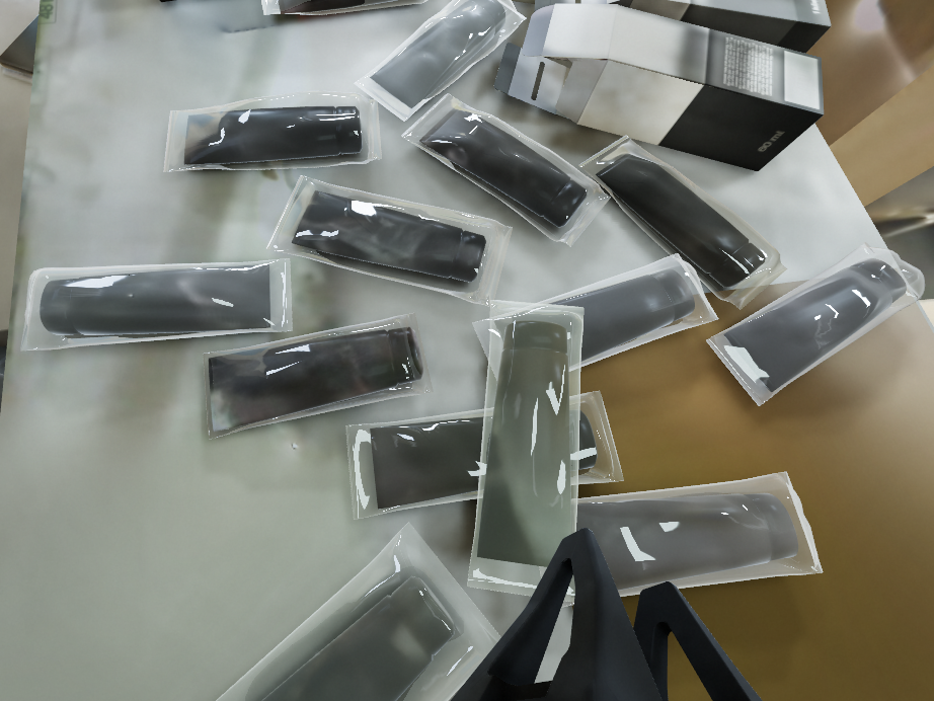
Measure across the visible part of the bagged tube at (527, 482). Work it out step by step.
Physical size: about 16.1 cm
Opposite edges: (518, 594), (542, 304)
Apparent size = sqrt((542 - 518)^2 + (594 - 304)^2) = 291 px
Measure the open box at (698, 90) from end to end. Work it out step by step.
Physical size: about 22.9 cm
Opposite edges: (522, 45), (816, 121)
Apparent size = sqrt((816 - 522)^2 + (121 - 45)^2) = 304 px
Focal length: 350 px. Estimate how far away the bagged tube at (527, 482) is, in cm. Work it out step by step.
Depth = focal length * physical size / apparent size = 350 * 16.1 / 291 = 19.4 cm
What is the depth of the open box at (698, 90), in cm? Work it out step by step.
Depth = focal length * physical size / apparent size = 350 * 22.9 / 304 = 26.4 cm
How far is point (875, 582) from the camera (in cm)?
22.0
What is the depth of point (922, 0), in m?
0.701
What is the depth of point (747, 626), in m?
0.209
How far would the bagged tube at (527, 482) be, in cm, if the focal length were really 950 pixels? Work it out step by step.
Depth = focal length * physical size / apparent size = 950 * 16.1 / 291 = 52.6 cm
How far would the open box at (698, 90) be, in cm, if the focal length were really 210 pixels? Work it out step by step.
Depth = focal length * physical size / apparent size = 210 * 22.9 / 304 = 15.8 cm
